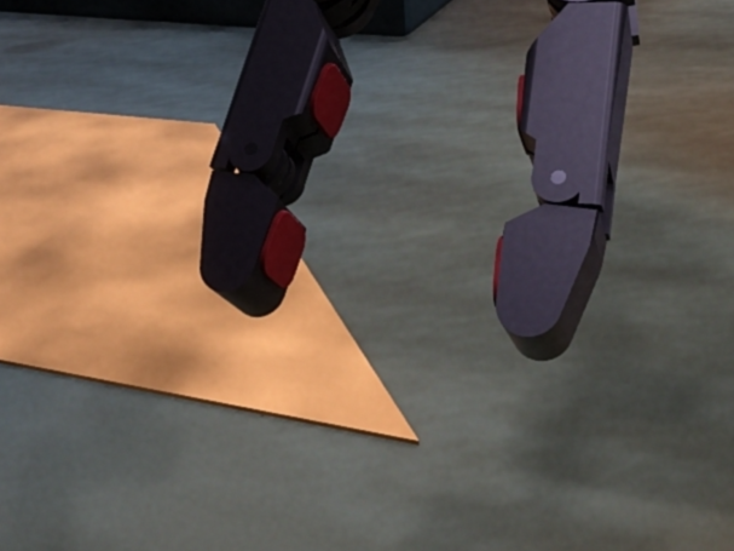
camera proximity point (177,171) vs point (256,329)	point (256,329)
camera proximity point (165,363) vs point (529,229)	point (529,229)
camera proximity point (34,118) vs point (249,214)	point (249,214)
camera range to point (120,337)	1.34 m
